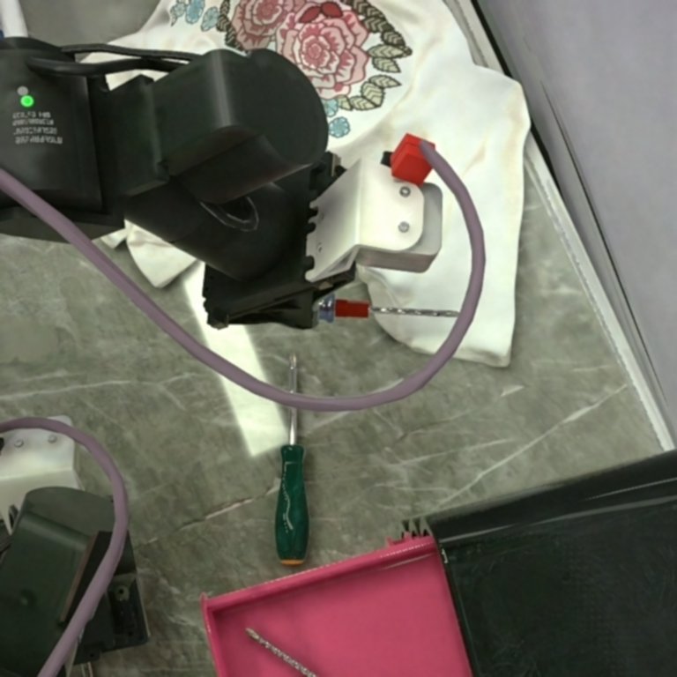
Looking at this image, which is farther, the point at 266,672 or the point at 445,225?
the point at 445,225

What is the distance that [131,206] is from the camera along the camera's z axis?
514 millimetres

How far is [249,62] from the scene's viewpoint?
46.7 cm

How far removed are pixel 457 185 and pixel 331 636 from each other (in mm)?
317

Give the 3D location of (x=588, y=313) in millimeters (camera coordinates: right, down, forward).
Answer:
(203, -20, 853)

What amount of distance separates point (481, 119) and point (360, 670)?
448 mm

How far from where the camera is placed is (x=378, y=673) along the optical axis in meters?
0.66

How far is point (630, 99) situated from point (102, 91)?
410 millimetres

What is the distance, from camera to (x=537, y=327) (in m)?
0.85

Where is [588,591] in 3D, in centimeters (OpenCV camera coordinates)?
(14.9, 15.1, 62.7)

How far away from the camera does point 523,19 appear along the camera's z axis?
0.91 m

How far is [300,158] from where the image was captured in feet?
1.57

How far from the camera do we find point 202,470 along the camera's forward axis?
0.81 m

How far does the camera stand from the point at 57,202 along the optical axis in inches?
18.37

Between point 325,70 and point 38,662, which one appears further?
point 325,70

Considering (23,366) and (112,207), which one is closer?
(112,207)

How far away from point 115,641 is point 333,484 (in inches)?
8.39
